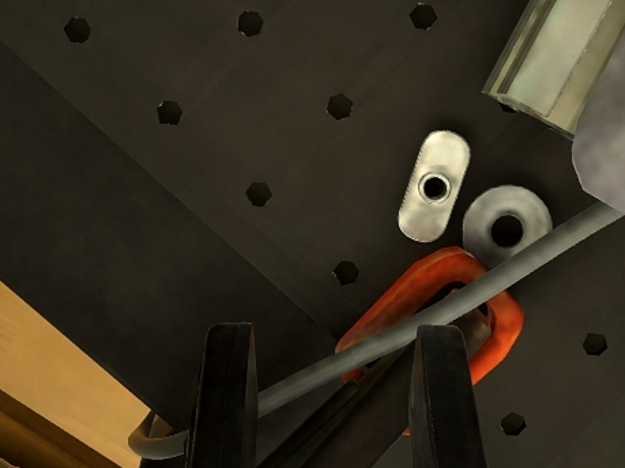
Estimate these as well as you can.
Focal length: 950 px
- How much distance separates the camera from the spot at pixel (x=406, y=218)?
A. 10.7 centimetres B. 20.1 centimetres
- B
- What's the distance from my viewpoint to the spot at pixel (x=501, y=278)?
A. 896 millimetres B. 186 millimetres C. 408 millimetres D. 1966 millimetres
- B
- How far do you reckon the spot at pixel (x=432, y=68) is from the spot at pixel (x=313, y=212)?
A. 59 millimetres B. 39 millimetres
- B
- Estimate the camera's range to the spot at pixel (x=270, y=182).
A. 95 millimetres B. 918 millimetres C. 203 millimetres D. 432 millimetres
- C
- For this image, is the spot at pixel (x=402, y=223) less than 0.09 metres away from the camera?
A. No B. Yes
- A
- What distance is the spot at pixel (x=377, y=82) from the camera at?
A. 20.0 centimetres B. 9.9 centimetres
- A
